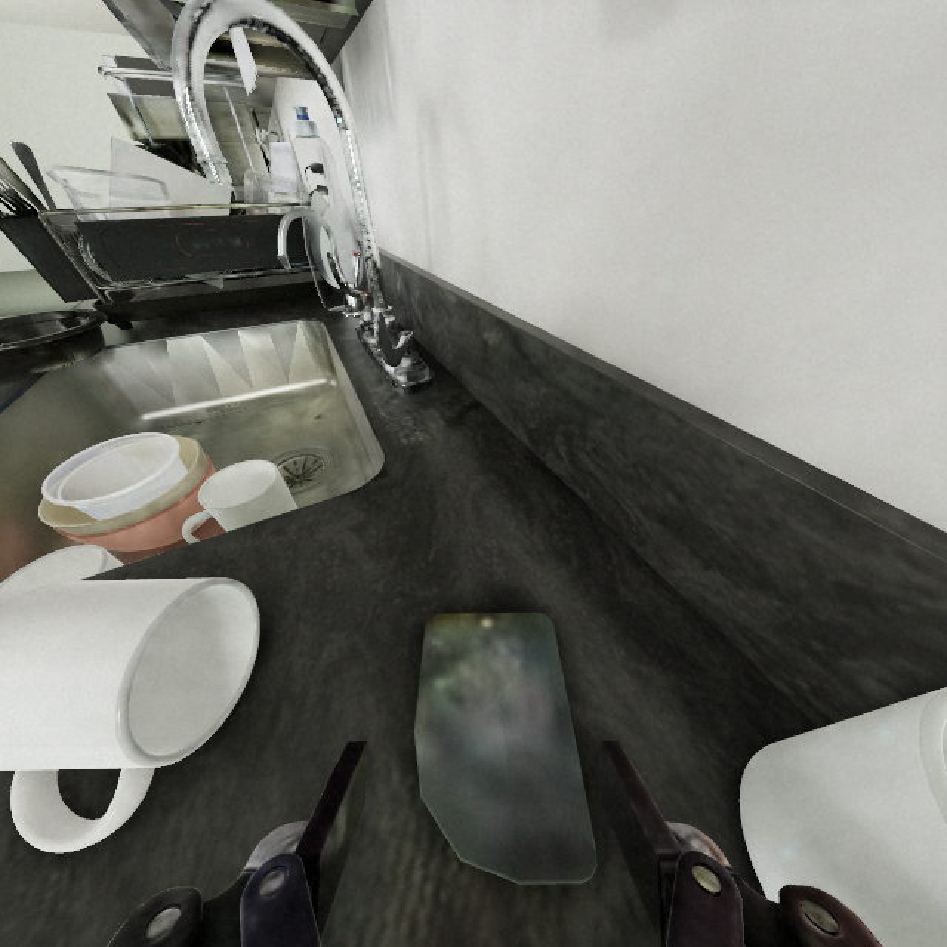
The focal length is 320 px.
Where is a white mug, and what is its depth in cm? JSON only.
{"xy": [181, 671], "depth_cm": 16.6}
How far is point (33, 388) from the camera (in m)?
0.429
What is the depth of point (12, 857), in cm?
12.3
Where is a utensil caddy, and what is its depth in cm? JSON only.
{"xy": [77, 289], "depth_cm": 53.3}
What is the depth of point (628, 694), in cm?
16.0
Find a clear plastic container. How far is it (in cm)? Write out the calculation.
Location: (122, 193)
Edges: (60, 186), (171, 200)
Apparent size = sqrt((171 - 60)^2 + (200 - 186)^2) = 112 px
Physical size ≈ 18.6 cm
Depth = focal length * physical size / apparent size = 320 * 18.6 / 112 = 53.1 cm
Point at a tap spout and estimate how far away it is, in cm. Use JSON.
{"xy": [213, 21], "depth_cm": 22.6}
